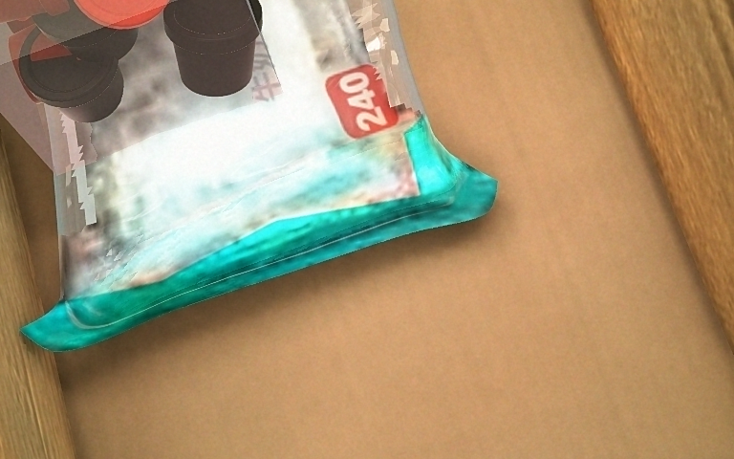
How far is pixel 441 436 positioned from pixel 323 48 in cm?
14.7

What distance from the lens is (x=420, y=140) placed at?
0.478 metres

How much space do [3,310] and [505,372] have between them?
0.183m

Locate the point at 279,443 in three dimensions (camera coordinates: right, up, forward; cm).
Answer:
(-3.2, -7.8, 48.4)

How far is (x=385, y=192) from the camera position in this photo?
48.2 cm

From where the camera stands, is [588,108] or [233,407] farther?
[588,108]

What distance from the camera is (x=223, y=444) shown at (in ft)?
1.586

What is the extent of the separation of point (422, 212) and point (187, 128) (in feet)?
0.306

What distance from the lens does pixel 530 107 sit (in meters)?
0.533

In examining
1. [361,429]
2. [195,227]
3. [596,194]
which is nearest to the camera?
[195,227]

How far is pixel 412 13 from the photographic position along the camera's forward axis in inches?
21.45

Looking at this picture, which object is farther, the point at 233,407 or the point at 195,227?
the point at 233,407

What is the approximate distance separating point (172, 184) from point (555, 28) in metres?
0.182

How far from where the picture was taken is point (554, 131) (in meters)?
0.530

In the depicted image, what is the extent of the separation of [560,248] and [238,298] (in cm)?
12.5

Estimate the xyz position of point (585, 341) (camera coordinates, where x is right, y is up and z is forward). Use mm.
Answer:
(82, -42, 501)

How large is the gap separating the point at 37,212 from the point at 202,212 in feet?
0.293

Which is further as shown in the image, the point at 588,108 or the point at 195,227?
the point at 588,108

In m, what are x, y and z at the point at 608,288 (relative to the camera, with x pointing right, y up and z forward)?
(0.092, -0.023, 0.509)

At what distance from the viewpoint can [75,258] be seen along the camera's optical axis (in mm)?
460

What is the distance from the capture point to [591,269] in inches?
20.11

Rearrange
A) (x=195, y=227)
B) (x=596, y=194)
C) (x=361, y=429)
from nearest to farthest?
(x=195, y=227), (x=361, y=429), (x=596, y=194)

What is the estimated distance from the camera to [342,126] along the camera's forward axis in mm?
465
